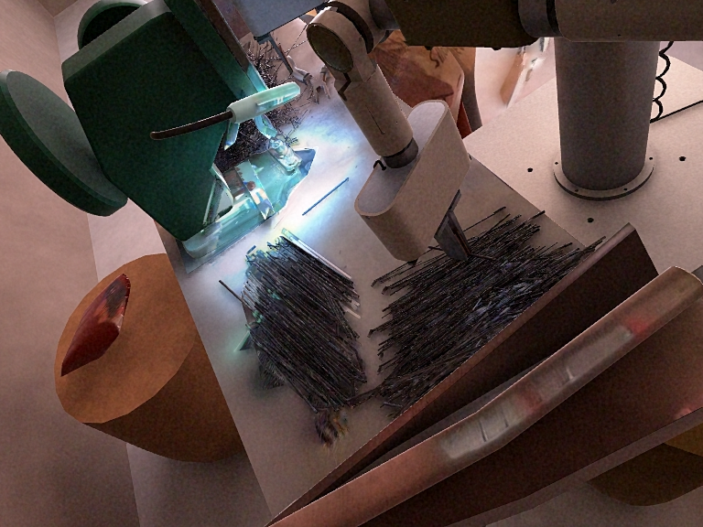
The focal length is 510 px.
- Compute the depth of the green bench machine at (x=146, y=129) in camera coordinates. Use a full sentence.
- The camera sees the green bench machine at (x=146, y=129) at a depth of 699 millimeters.
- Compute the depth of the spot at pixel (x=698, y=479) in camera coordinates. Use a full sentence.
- The camera sees the spot at pixel (x=698, y=479) at a depth of 725 millimeters.
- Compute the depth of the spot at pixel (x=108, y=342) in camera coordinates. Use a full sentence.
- The camera sees the spot at pixel (x=108, y=342) at a depth of 1072 millimeters.
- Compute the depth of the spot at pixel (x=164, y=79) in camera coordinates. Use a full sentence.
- The camera sees the spot at pixel (x=164, y=79) at a depth of 667 millimeters.
